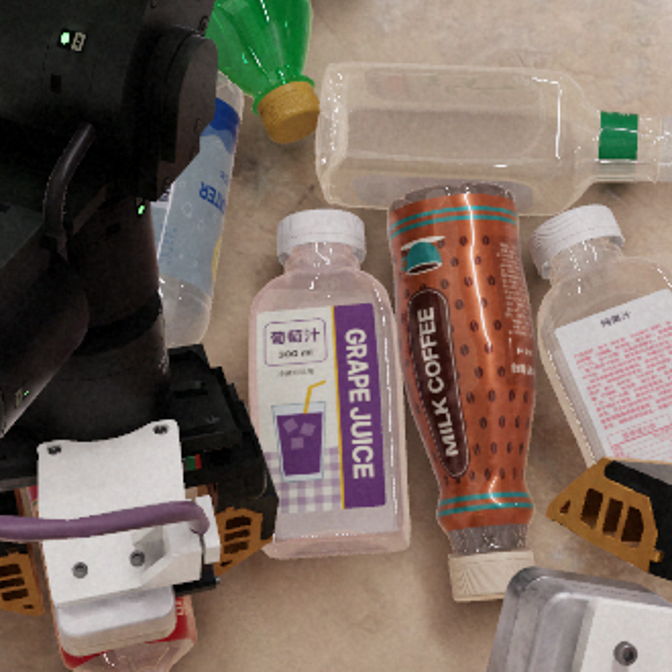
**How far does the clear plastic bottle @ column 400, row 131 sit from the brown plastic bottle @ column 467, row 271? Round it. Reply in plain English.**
Around 8 centimeters.

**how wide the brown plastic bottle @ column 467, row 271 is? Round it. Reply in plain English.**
It's about 6 centimeters across.

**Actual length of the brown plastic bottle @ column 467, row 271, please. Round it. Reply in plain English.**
It's about 16 centimeters long.

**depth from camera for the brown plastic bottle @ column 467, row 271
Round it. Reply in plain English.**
Its depth is about 71 centimeters.

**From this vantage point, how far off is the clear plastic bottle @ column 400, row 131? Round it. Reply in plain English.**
It's 75 centimeters away.

